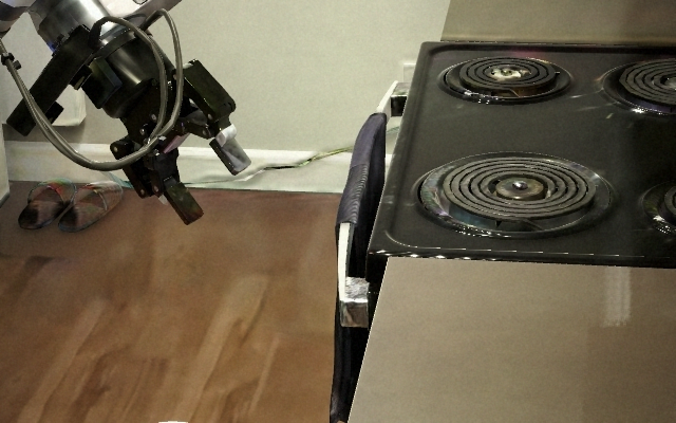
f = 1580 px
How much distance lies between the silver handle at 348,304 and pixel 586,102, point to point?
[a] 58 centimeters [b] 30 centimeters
a

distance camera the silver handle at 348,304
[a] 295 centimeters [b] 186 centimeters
b

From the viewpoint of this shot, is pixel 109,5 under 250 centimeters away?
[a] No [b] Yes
b

